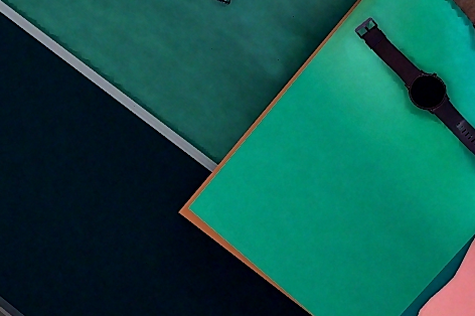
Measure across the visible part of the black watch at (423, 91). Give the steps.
Physical span: about 4.3 cm
Edge pixels: (412, 102), (439, 78)
Span in the image = sqrt((439 - 412)^2 + (102 - 78)^2) = 36 px
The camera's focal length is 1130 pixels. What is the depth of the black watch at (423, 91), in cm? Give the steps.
Depth = focal length * physical span / span in the image = 1130 * 4.3 / 36 = 135.0 cm
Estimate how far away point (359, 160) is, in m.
1.37
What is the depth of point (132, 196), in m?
1.45
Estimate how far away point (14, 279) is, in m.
1.46
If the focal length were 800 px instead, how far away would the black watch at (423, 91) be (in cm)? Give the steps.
Depth = focal length * physical span / span in the image = 800 * 4.3 / 36 = 95.6 cm
